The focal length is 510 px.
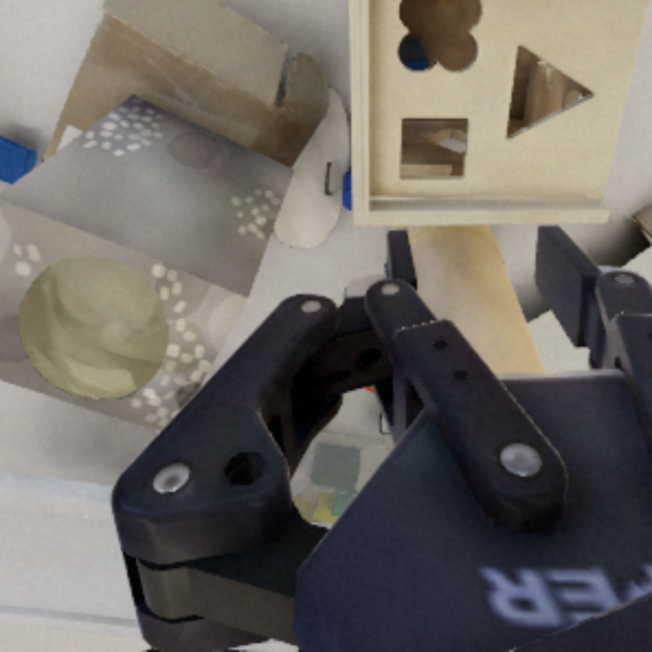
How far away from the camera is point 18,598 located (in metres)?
0.595

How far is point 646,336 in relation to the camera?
0.091 meters

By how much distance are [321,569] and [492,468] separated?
0.024m

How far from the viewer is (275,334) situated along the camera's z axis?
11.2cm

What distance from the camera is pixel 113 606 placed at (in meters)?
0.607

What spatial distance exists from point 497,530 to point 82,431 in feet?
2.038

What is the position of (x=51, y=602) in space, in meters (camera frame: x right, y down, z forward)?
(-0.236, 0.223, 0.601)

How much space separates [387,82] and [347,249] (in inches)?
9.08

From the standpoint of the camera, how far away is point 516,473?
0.071 meters

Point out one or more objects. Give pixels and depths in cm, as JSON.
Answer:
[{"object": "brown cardboard box", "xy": [227, 71], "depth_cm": 29.6}, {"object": "grey box", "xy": [150, 229], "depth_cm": 24.7}, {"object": "wooden toy box", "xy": [510, 80], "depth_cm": 21.6}]

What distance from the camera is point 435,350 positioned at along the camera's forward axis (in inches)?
3.71

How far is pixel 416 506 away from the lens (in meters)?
0.079

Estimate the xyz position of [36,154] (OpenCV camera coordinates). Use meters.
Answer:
(-0.215, -0.140, 0.401)

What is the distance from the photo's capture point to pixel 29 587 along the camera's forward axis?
1.911 ft
